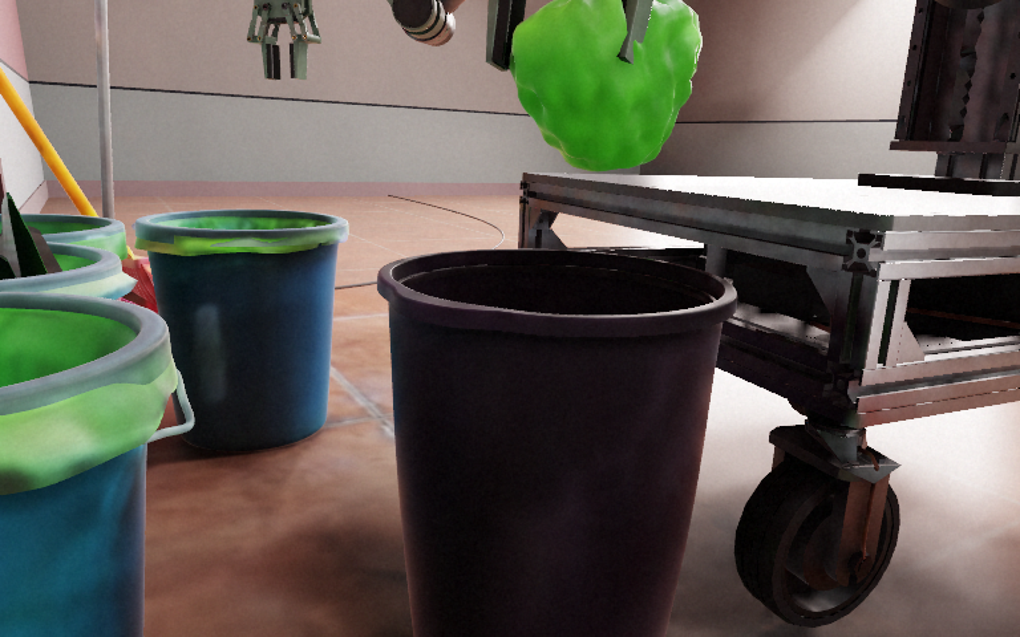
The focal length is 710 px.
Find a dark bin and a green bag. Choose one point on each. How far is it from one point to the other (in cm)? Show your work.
Dark bin: at (501, 516), depth ≈ 44.3 cm
Green bag: at (578, 104), depth ≈ 43.0 cm
Difference in the image plane ≈ 25.7 cm
Depth difference = 44.3 − 43.0 = 1.3 cm
Straight-line distance = √(difference in the image plane² + depth difference²) = √(25.7² + 1.3²) = 25.7 cm
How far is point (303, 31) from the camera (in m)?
1.033
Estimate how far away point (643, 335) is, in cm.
40.5
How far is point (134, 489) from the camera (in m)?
0.396
